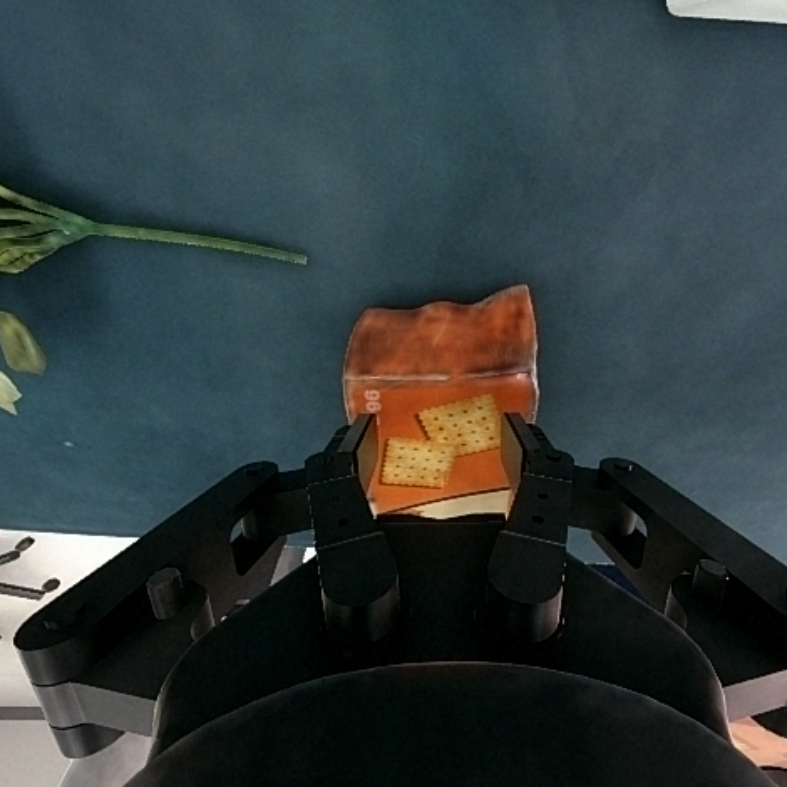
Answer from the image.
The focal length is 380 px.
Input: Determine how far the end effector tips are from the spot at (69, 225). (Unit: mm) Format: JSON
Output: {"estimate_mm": 177}
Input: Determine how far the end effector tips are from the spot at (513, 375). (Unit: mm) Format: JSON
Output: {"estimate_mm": 40}
